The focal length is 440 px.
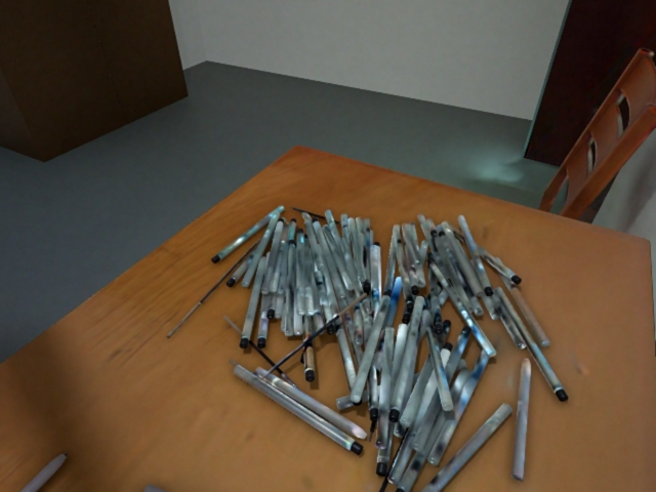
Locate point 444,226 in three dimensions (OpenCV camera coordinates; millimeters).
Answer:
(161, -28, 603)

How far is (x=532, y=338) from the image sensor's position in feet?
1.504

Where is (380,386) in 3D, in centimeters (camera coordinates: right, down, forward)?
(4.8, 12.9, 39.9)

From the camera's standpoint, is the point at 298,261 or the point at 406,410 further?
the point at 298,261

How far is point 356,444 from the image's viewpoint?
0.371 metres

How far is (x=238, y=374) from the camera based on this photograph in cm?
42.8

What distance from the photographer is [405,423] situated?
14.54 inches

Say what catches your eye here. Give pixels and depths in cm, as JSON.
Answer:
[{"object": "grey pen", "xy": [280, 286], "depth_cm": 50.7}, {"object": "wooden chair", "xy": [633, 83], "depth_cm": 103.6}]

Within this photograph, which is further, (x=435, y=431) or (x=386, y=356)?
(x=386, y=356)

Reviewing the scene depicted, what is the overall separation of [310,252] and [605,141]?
0.871 m

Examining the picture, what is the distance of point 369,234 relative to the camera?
23.18 inches

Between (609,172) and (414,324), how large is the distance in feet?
2.203

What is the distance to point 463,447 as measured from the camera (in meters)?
0.370

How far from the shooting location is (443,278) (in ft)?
1.677

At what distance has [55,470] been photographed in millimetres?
361

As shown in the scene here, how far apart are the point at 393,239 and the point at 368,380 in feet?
0.763

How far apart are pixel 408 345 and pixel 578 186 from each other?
2.842 ft

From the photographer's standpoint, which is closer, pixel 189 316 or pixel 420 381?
pixel 420 381
